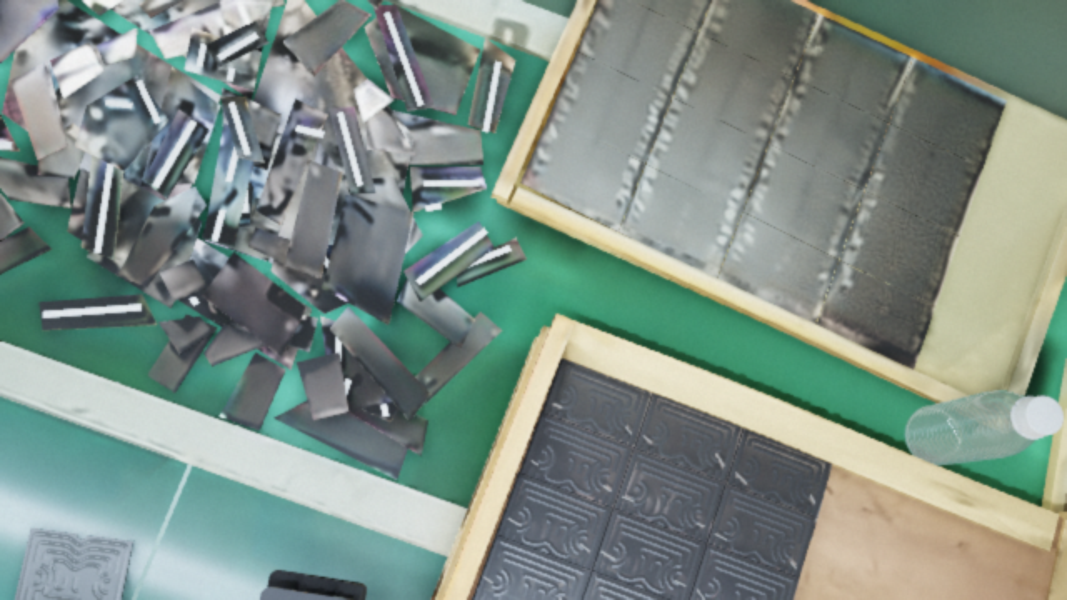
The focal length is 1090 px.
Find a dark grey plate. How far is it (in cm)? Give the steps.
Location: (329, 40)
Opposite edges: (298, 58), (352, 5)
Apparent span = √((352 - 298)² + (58 - 5)²) = 76 px
Real span ≈ 7.0 cm
Distance = focal length · real span / apparent span = 1090 · 7.0 / 76 = 100.4 cm
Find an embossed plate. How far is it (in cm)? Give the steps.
Location: (667, 557)
Opposite edges: (601, 538), (696, 574)
Apparent span = √((696 - 601)² + (574 - 538)²) = 102 px
Real span ≈ 8.0 cm
Distance = focal length · real span / apparent span = 1090 · 8.0 / 102 = 85.5 cm
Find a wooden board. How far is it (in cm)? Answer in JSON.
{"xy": [911, 507], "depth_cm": 89.9}
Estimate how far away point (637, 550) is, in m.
0.86
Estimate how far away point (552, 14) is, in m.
1.00
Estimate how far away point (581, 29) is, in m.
0.97
